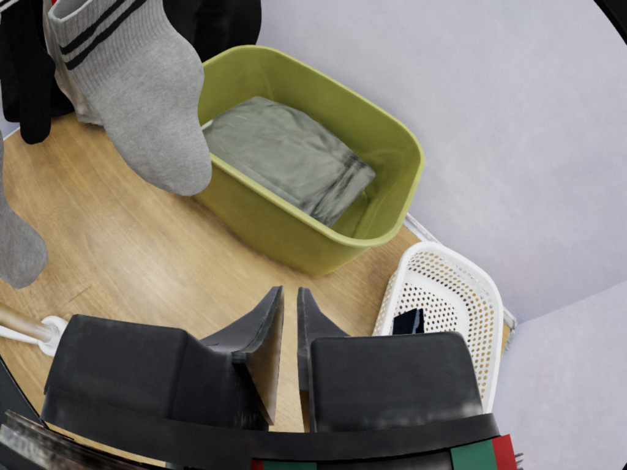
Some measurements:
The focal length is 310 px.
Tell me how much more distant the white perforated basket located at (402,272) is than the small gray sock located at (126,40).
Estimated 12.4 inches.
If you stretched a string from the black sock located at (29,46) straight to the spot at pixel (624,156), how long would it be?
They're about 36.6 inches apart.
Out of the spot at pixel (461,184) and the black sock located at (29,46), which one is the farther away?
The spot at pixel (461,184), by depth.
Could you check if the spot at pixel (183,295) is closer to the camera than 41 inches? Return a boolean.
true
